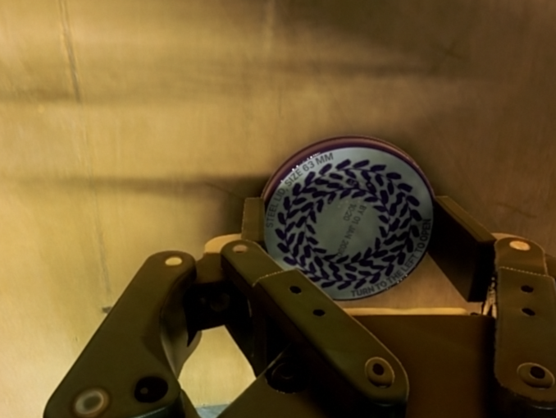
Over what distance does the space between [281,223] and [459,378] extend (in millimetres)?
87

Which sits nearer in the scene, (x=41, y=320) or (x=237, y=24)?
(x=237, y=24)

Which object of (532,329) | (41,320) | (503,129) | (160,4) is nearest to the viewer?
(532,329)

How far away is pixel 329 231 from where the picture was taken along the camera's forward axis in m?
0.163

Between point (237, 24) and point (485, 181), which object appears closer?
point (237, 24)

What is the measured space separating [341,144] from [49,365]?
165 millimetres

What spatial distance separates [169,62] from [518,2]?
0.115 meters

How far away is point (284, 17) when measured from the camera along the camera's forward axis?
0.456ft

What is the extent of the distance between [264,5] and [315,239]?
84mm

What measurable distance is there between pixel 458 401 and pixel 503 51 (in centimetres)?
11.8

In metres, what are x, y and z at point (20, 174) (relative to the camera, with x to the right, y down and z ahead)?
(-0.099, -0.013, 0.155)

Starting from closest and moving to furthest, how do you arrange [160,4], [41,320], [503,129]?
[160,4] < [503,129] < [41,320]

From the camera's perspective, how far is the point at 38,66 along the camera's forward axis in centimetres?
14.1

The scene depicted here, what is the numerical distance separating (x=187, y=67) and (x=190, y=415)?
0.358 ft

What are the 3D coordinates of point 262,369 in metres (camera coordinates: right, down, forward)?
(-0.004, 0.040, 0.106)

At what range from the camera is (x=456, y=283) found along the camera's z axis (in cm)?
14.7

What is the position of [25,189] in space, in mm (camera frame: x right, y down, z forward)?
(-98, -8, 158)

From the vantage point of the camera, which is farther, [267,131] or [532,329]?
[267,131]

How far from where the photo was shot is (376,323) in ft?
0.315

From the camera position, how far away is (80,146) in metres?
0.152

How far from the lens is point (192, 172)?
0.520 feet

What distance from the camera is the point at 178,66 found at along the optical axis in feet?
0.470

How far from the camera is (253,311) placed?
105mm
